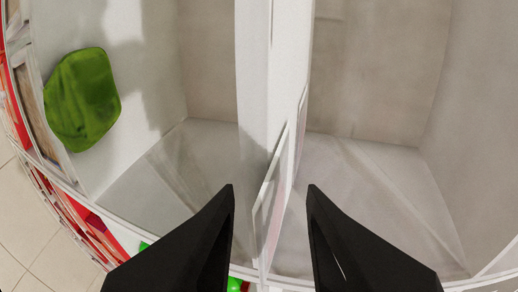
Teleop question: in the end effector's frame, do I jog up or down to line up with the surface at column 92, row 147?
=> down
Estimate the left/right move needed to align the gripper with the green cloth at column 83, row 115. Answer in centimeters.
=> 20.6cm to the left
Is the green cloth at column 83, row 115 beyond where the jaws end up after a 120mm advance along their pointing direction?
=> no
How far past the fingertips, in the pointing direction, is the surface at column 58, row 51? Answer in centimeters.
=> 9.7cm
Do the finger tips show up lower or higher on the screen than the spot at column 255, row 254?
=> higher
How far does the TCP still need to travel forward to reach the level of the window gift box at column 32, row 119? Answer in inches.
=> 4.9in
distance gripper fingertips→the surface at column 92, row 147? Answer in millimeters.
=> 266mm
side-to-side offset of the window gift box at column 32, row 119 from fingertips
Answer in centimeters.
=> 41.8cm to the left
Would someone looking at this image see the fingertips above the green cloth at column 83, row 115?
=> no
